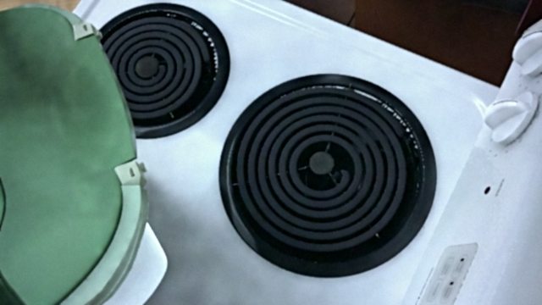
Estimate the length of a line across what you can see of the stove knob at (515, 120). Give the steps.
Actual span ≈ 3.0 cm
Edges: (505, 99), (521, 132)
Span in pixels = √((521 − 505)² + (132 − 99)²) = 37 px
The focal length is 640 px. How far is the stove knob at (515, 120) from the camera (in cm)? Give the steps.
Distance from the camera = focal length × actual span / span in pixels = 640 × 3.0 / 37 = 51.9 cm
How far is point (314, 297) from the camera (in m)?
0.688
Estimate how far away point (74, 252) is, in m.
0.446
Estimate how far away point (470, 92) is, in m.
0.757
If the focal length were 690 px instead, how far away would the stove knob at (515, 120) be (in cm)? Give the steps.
Distance from the camera = focal length × actual span / span in pixels = 690 × 3.0 / 37 = 55.9 cm
